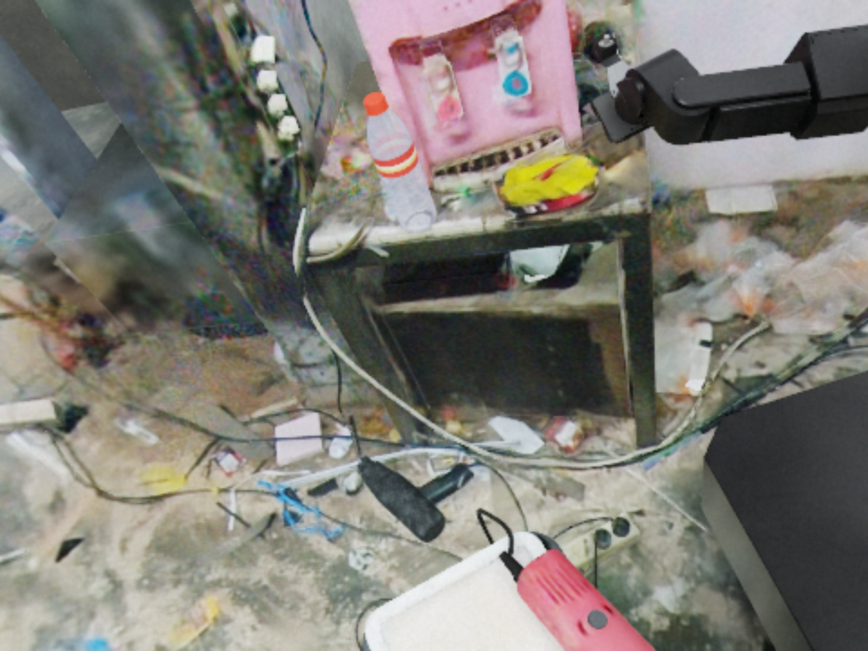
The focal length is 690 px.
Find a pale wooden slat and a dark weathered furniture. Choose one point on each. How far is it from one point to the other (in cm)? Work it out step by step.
Pale wooden slat: at (11, 411), depth ≈ 213.2 cm
Dark weathered furniture: at (496, 342), depth ≈ 142.9 cm
Gap across the image ≈ 141.7 cm
Depth gap = 213.2 − 142.9 = 70.3 cm
Straight-line distance = √(gap across the image² + depth gap²) = √(141.7² + 70.3²) = 158.2 cm
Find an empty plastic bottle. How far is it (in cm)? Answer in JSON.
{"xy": [396, 143], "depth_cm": 94.2}
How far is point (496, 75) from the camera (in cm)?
101.5
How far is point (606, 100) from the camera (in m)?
0.951
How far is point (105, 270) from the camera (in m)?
2.020
